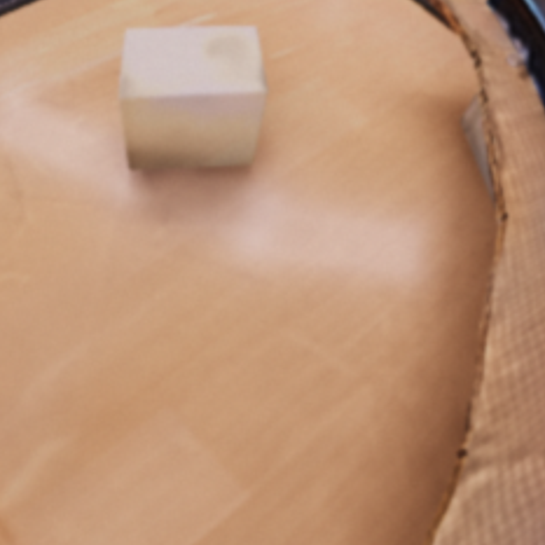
(1) Given the spot at pixel (302,249) and the pale block at (214,87), return the one closer to the camera. Reply in plain English.
Solution: It's the pale block at (214,87).
(2) Given the spot at pixel (291,398) and the spot at pixel (366,127), return the one closer to the camera. Reply in plain English.
Solution: It's the spot at pixel (291,398).
(3) Given the spot at pixel (408,5) and the spot at pixel (384,536), return the one closer to the camera. Reply in plain English.
Solution: It's the spot at pixel (384,536).
(4) distance from camera to the spot at pixel (244,468), in m? Reply in plain English.
Solution: 0.158 metres or so.
(5) Distance of the spot at pixel (230,33) from the lens, in m? Reply in plain English.
Solution: It's about 0.174 metres away.
